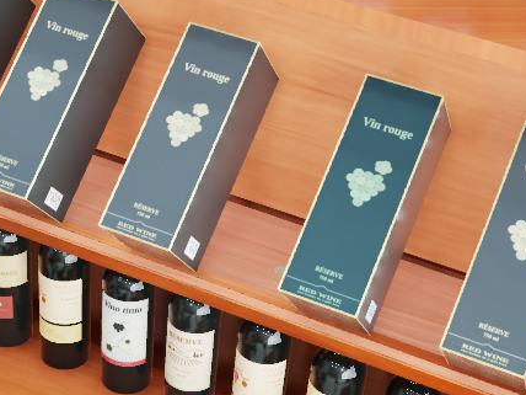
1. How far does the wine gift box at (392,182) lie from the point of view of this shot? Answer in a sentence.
The photo places the wine gift box at (392,182) at a depth of 1178 millimeters.
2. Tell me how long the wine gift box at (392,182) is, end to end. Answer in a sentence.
Tip to tip, the wine gift box at (392,182) measures about 277 millimeters.
